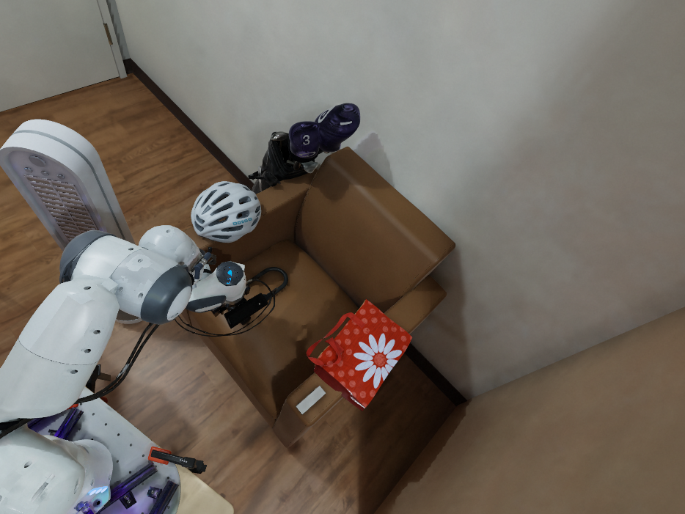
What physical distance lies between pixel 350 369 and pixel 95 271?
2.516ft

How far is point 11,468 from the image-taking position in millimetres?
545

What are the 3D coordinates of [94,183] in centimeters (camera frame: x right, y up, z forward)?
(-70.3, 20.7, 109.8)

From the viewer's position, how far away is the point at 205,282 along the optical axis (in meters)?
1.03

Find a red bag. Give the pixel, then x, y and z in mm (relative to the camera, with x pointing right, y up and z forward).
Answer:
(372,352), at (92, -299, 1223)

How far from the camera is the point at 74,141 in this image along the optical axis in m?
1.02

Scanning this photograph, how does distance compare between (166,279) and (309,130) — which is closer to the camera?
(166,279)

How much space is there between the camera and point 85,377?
1.951 feet

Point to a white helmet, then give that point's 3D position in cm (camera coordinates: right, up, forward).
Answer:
(207,227), at (-44.4, 9.5, 126.8)

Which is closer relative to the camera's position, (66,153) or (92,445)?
(92,445)

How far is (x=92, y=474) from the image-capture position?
80.1cm

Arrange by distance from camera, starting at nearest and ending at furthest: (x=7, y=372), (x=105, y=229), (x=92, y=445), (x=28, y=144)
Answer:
(x=7, y=372) → (x=92, y=445) → (x=28, y=144) → (x=105, y=229)

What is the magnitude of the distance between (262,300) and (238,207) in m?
0.32

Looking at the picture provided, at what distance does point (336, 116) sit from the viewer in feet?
3.92

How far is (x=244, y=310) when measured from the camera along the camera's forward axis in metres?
1.18

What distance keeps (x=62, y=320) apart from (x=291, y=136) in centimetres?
82.7

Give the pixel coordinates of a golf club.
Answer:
[304,151]

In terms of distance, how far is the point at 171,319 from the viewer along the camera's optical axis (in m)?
0.68

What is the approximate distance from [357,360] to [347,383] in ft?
0.25

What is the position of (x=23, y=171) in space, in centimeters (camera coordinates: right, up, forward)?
(-86.0, 22.8, 104.7)
